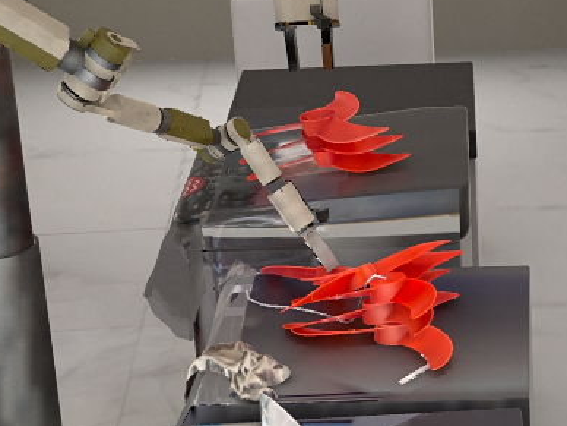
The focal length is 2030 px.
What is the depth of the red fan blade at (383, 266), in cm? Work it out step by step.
Physical size ≈ 32.8 cm
Endpoints: (282, 310), (446, 240)
Size in pixels = √((446 − 282)² + (310 − 240)²) = 178 px
Distance = focal length × physical size ÷ size in pixels = 2030 × 32.8 ÷ 178 = 374.1 cm
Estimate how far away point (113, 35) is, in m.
3.500
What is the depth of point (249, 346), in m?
3.594
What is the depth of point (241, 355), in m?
3.583
